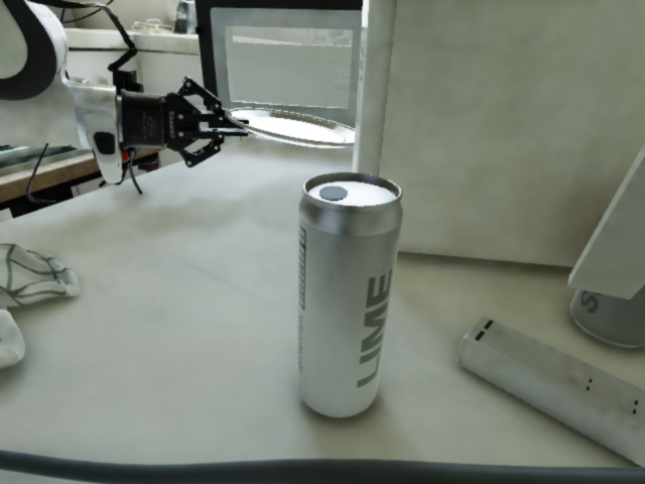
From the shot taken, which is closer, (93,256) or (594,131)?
(594,131)

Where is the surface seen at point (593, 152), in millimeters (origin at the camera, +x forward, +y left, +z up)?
(368, -260, 86)

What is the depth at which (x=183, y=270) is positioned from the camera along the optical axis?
0.416m

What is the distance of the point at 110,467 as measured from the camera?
18.6 centimetres

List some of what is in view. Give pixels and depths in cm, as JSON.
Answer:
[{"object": "long white bar", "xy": [565, 382], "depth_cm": 26.0}, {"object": "silver can", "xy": [354, 262], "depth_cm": 19.7}]

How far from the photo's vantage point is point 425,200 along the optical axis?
412 millimetres

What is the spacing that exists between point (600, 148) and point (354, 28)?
0.589 metres

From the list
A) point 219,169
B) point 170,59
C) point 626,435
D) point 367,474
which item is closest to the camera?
point 367,474

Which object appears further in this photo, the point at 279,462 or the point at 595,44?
the point at 595,44

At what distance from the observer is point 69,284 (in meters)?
0.369

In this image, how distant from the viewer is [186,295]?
37.7cm

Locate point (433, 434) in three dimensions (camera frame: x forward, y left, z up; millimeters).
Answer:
(253, -74, -127)

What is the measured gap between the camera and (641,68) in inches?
13.06

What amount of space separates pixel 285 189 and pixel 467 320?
0.388 metres

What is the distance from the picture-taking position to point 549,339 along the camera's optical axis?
1.113ft

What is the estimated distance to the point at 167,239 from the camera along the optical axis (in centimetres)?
47.7

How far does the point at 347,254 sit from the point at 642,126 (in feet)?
1.122

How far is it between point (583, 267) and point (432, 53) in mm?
252
